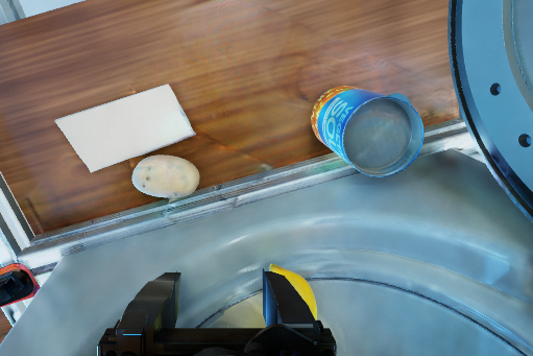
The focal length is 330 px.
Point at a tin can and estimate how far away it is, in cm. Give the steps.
Location: (332, 112)
Edges: (330, 148), (356, 87)
Apparent size = sqrt((356 - 330)**2 + (148 - 87)**2) = 66 px
True size ~ 5.8 cm
Depth = focal length * true size / apparent size = 330 * 5.8 / 66 = 29.0 cm
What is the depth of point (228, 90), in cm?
31.3
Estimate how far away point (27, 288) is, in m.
0.308
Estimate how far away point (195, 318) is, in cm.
23.6
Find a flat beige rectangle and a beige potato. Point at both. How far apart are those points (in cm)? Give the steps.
Flat beige rectangle: at (161, 121), depth ~ 31.5 cm
Beige potato: at (170, 171), depth ~ 30.1 cm
Difference across the image ~ 4.8 cm
Depth difference = 31.5 - 30.1 = 1.4 cm
Straight-line distance = sqrt(difference across the image**2 + depth difference**2) = sqrt(4.8**2 + 1.4**2) = 5.0 cm
